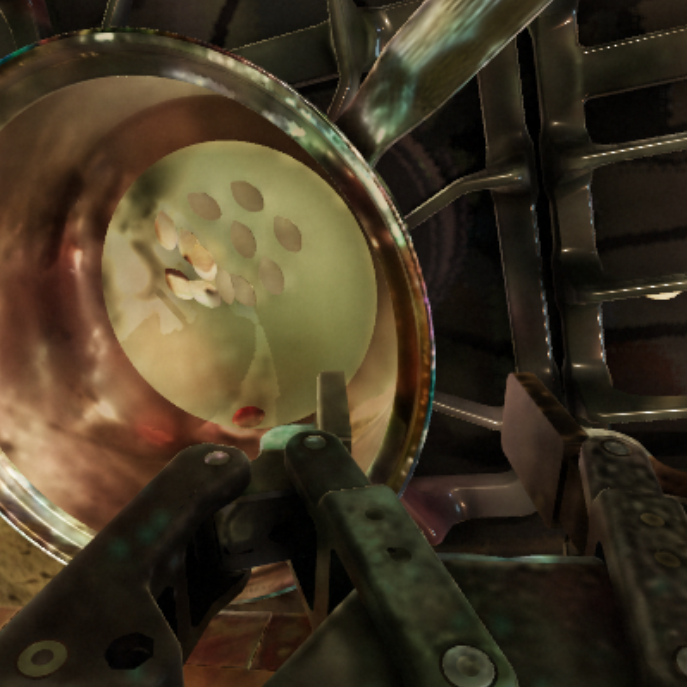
Query: What is the range offset of the grate at (631, 62) behind pixel (448, 560), in cm? A rough figure will do.
Result: Around 15 cm deeper.
Query: Camera distance of the silver saucepan at (12, 331), in cm? A rough figure will do.
Result: Maybe 25 cm.
Query: what is distance of pixel (245, 288) to the camera
I need it in cm. A rough figure will do.
Result: Its depth is about 26 cm.
Query: which of pixel (293, 610) and pixel (593, 11) does the camera see from farther away
Result: Probably pixel (293, 610).
Query: distance from camera to pixel (632, 341), in cm? A rough figure will do.
Result: It's about 31 cm away.
